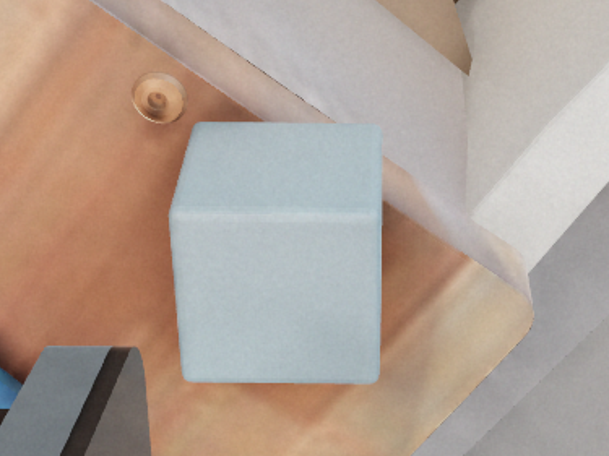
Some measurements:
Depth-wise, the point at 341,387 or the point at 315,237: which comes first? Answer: point at 315,237
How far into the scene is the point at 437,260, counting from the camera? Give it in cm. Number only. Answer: 19.1
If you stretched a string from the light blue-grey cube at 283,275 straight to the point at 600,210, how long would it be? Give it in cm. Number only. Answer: 64.2
